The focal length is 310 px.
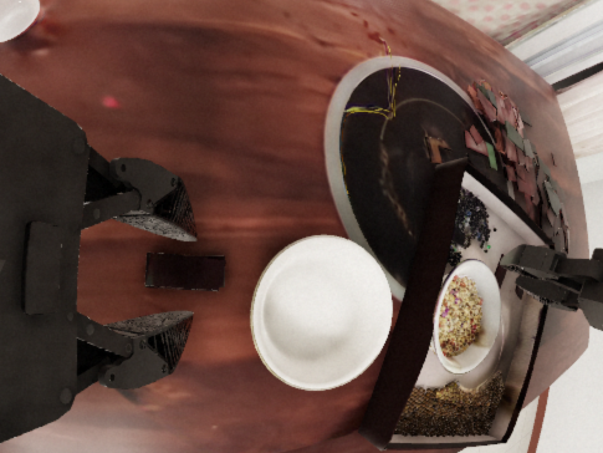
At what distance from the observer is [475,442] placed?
266 millimetres

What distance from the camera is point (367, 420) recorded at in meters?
0.240

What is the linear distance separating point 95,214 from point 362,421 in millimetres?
275

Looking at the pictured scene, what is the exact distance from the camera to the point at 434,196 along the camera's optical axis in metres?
0.303

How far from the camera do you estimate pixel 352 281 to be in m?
0.245

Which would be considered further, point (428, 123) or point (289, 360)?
point (428, 123)

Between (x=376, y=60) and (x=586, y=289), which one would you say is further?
(x=376, y=60)

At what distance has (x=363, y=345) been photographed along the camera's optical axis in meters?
0.223

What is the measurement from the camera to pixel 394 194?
11.62 inches

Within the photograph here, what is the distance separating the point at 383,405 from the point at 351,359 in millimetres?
67

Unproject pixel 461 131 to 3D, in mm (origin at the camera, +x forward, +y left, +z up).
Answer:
(359, -213, 128)

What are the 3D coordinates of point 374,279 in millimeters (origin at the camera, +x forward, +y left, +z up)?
(228, -56, -40)

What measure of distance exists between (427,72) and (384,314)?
0.317 meters

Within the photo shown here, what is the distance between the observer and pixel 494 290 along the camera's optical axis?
0.274 metres

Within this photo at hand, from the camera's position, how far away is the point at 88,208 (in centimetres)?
8.6

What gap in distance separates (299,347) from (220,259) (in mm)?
92

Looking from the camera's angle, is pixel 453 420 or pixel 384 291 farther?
pixel 453 420

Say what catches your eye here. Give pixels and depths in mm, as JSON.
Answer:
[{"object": "shallow rectangular tray", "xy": [519, 364], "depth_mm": 324}, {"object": "clear water bottle", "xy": [25, 21], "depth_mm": 165}, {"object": "large round black board", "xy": [382, 174], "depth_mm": 293}, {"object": "dark rectangular block", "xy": [167, 275], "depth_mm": 200}, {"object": "white round container", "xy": [313, 319], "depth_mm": 239}, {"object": "white bowl", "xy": [494, 304], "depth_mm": 275}]
